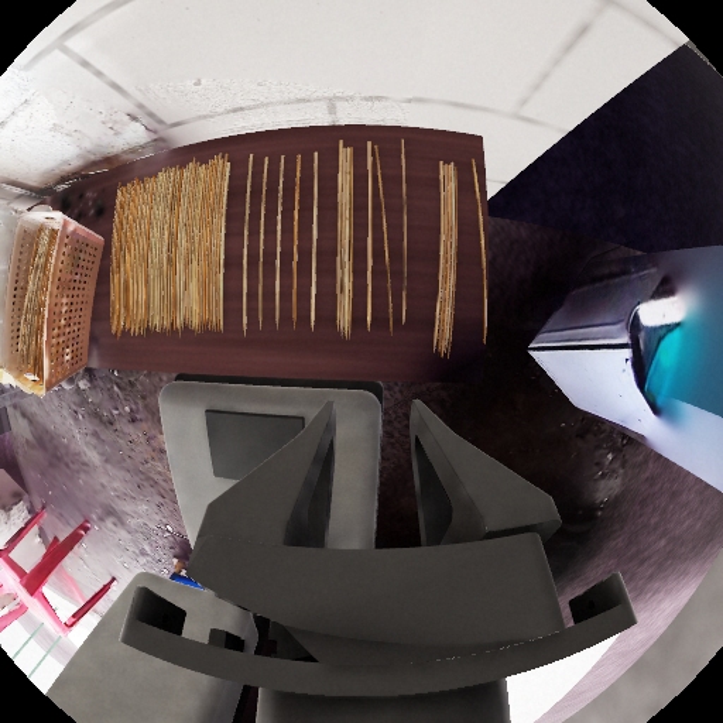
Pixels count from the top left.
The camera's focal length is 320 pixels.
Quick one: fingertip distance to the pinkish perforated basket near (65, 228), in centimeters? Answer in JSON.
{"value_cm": 44.7}
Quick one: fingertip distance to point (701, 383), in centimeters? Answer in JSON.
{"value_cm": 38.2}
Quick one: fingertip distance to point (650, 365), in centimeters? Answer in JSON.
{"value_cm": 41.6}
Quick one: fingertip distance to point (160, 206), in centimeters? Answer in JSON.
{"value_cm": 41.6}
